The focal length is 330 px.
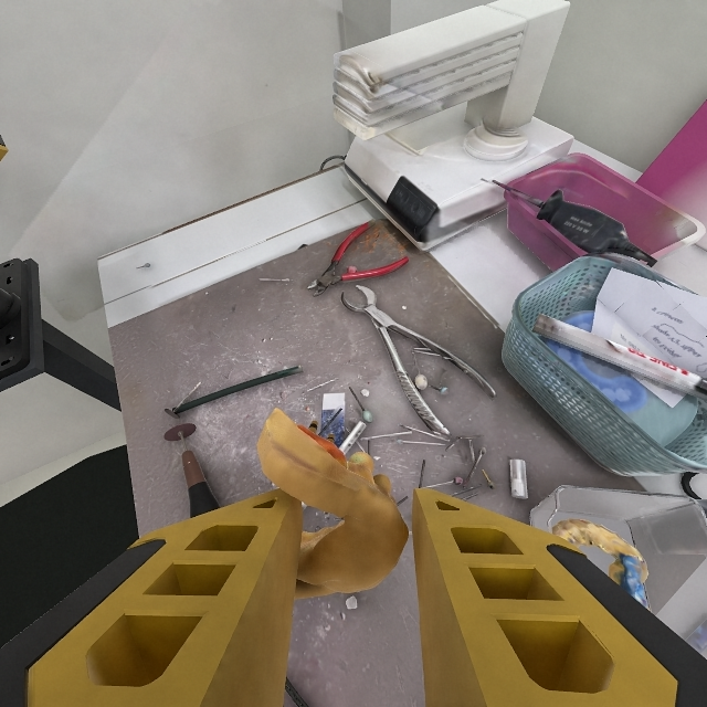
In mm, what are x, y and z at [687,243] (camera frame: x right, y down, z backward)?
(323, -106, -319)

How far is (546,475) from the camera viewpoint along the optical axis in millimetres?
277

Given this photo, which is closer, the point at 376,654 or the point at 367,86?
the point at 376,654

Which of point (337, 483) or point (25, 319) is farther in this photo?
point (25, 319)

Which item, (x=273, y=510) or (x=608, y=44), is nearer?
(x=273, y=510)

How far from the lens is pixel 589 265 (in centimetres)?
29.8

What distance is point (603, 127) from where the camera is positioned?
0.479m

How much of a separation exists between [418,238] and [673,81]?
36.0cm

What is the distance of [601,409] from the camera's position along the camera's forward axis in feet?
0.758

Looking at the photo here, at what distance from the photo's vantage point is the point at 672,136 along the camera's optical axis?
41.9 cm

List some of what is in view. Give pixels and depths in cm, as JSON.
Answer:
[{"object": "dark green rod", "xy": [214, 396], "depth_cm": 33.3}, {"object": "yellow dental cast", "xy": [309, 465], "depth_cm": 7.3}, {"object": "white marker", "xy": [656, 367], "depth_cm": 25.6}, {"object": "white bench machine", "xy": [423, 123], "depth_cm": 45.0}]

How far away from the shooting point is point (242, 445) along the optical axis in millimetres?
312

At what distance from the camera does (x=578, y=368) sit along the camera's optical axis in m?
0.279

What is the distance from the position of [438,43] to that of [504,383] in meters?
0.323

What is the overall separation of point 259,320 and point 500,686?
383 mm

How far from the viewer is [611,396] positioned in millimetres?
268

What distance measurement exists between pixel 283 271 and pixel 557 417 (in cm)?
34.1

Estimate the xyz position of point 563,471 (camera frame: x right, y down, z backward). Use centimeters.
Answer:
(17.7, 9.9, -27.8)
